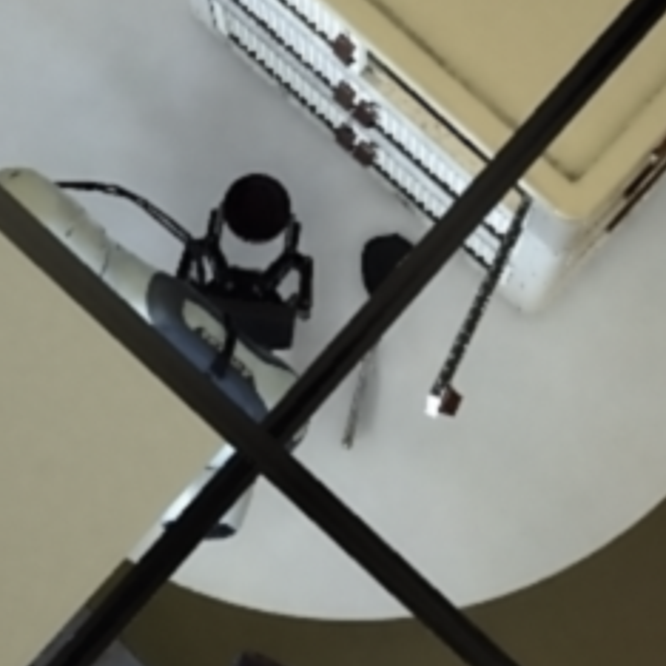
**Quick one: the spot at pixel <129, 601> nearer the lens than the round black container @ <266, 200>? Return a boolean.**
true

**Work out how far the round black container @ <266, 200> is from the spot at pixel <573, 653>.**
3.4 feet

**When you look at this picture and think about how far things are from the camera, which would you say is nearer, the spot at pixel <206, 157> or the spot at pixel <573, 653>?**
the spot at pixel <206, 157>

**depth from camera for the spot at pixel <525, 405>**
13.2 feet

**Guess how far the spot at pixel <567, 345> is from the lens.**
13.2 feet

